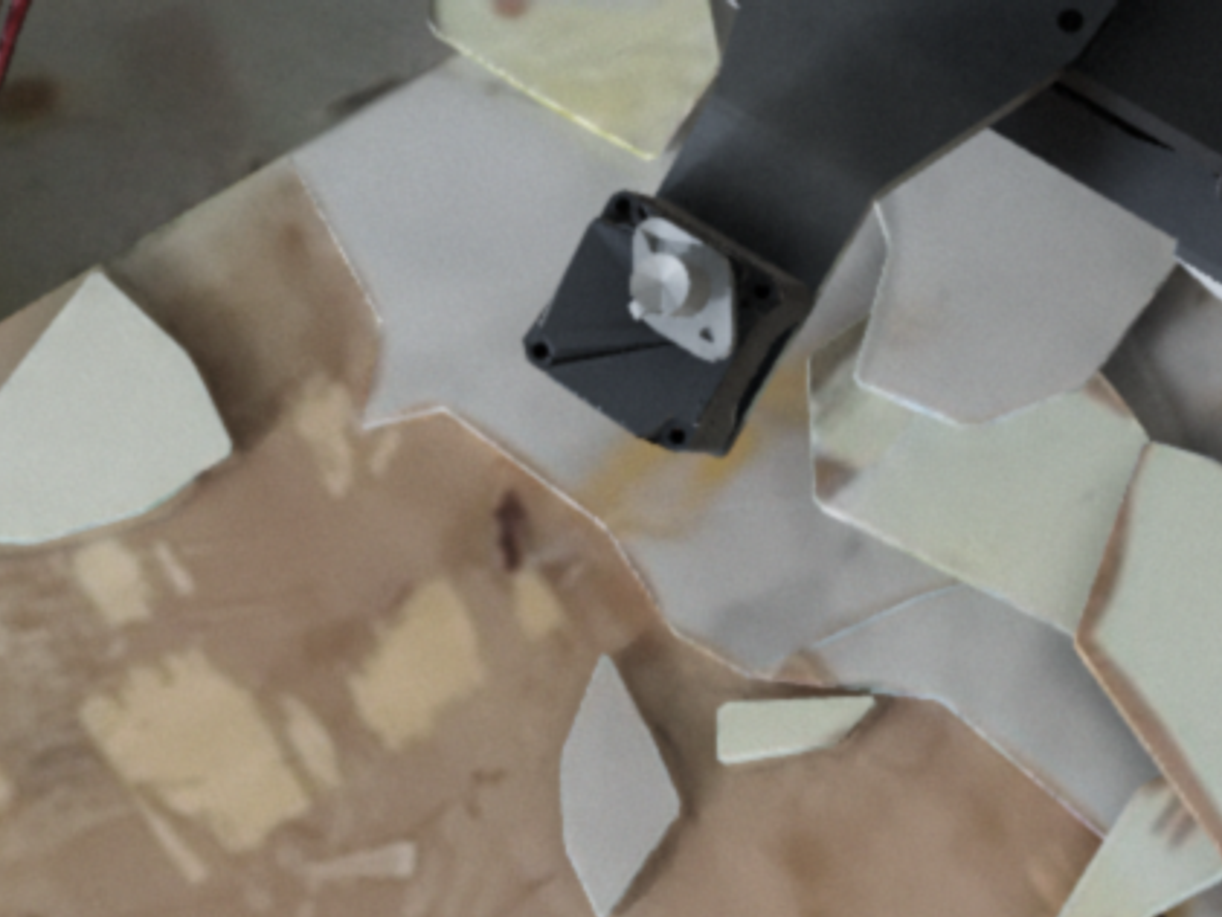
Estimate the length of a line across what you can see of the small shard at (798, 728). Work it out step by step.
Real size ~ 2.1 cm
Edge pixels: (717, 732), (858, 726)
Apparent size = sqrt((858 - 717)**2 + (732 - 726)**2) = 141 px
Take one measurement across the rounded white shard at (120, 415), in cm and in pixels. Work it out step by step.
Real size ~ 4.0 cm
Edge pixels: (20, 543), (177, 344)
Apparent size = sqrt((177 - 20)**2 + (543 - 344)**2) = 253 px
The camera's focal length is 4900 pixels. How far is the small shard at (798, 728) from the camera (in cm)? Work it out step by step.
Distance = focal length * real size / apparent size = 4900 * 2.1 / 141 = 73.0 cm
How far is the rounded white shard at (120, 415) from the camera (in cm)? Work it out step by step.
Distance = focal length * real size / apparent size = 4900 * 4.0 / 253 = 77.5 cm
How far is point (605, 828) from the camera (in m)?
0.730
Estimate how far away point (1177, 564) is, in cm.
72.7
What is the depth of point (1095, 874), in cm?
71.8
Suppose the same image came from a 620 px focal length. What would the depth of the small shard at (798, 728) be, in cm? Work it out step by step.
Distance = focal length * real size / apparent size = 620 * 2.1 / 141 = 9.2 cm
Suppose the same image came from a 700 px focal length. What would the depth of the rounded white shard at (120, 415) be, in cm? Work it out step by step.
Distance = focal length * real size / apparent size = 700 * 4.0 / 253 = 11.1 cm
